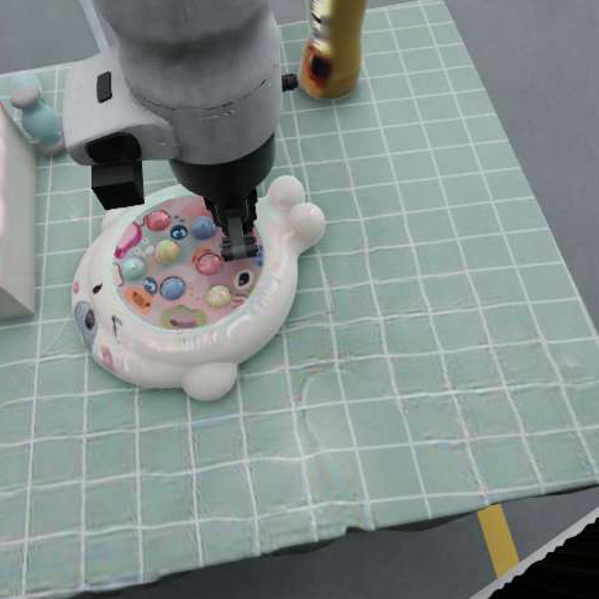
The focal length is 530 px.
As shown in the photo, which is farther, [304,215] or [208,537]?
[304,215]

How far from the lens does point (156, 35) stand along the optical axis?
8.81 inches

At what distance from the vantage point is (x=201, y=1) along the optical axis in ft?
0.695

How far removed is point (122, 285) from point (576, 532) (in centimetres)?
95.1

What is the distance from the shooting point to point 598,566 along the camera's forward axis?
32.01 inches

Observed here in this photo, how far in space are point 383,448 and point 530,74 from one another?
1.450 meters

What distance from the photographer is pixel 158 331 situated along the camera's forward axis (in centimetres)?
46.1

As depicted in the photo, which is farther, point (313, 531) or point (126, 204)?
point (313, 531)

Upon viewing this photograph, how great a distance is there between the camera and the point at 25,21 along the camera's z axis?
78.9cm

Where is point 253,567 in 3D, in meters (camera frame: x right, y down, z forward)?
(-0.091, 0.515, 1.046)

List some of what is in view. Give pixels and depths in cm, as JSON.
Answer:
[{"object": "light blue handled toy", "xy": [31, 94], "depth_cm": 53.2}, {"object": "orange drink bottle", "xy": [330, 0], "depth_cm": 49.3}]

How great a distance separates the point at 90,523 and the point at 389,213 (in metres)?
0.407

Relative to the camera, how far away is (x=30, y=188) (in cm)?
55.9

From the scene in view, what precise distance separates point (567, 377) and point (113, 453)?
41.3 cm

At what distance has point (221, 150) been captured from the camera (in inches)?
11.70

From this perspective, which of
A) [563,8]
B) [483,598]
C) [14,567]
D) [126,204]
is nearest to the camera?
[126,204]

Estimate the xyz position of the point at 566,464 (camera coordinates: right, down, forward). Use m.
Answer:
(0.224, 0.139, 0.470)

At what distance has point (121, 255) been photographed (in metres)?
0.489
